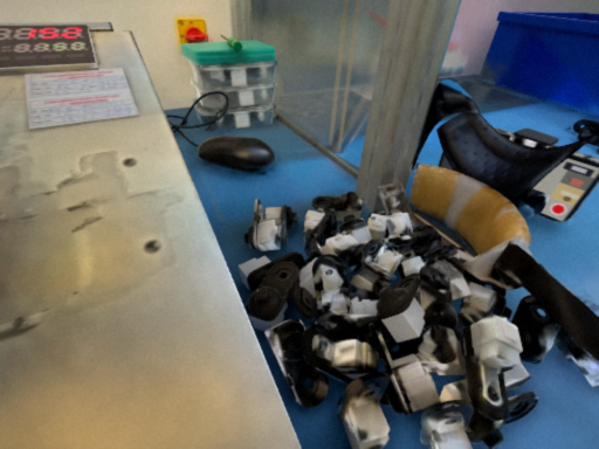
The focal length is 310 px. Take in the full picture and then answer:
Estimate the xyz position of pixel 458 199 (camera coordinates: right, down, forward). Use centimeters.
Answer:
(16.5, -2.6, 32.6)

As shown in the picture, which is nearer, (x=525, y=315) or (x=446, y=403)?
(x=446, y=403)

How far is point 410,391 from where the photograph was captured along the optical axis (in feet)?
0.594

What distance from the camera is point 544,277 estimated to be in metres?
0.205

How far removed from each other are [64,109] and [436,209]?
13.11 inches

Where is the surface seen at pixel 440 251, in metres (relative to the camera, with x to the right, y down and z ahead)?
(0.127, 0.025, 0.282)

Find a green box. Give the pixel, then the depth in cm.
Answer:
(201, 50), 45.6 cm

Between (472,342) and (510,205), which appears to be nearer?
(472,342)

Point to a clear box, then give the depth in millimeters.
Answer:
(259, 97), 534 millimeters

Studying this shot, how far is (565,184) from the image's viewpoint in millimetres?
323

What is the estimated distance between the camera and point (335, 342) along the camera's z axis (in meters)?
0.201

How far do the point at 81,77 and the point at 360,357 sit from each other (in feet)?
0.695

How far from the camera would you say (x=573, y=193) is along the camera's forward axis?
1.057 ft

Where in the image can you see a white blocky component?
(414, 385)

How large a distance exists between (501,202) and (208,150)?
345mm

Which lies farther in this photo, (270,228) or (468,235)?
(468,235)

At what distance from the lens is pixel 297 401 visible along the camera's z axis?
0.189 metres

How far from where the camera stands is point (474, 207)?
1.021 feet

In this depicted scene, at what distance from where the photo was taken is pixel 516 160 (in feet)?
1.068

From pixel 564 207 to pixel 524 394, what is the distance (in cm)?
24.6
